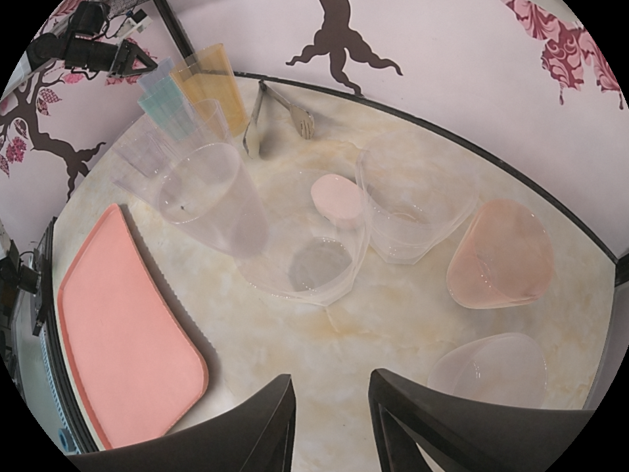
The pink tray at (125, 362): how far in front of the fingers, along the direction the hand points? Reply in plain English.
11.9 cm more.
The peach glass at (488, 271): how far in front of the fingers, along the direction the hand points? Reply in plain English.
9.8 cm more.
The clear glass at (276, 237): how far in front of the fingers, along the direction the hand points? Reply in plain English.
11.7 cm more.
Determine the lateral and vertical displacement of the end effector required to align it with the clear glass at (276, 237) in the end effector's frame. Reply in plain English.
Move 3.5 cm to the left and 4.5 cm up.
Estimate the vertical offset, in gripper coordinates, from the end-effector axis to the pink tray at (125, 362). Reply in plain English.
In the tool frame, the vertical correction needed to align with the pink tray at (125, 362) is 11.5 cm down.
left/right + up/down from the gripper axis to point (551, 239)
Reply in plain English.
The alignment correction needed for point (551, 239) in the gripper's frame is 27.0 cm to the right and 3.9 cm up.
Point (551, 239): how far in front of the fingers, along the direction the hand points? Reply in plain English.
10.1 cm more.
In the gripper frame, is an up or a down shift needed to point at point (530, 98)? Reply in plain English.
To aim directly at point (530, 98), the end effector must shift, in its own frame, up.
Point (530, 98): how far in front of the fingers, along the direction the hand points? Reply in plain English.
10.2 cm more.
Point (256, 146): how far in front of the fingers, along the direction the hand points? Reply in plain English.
23.7 cm more.
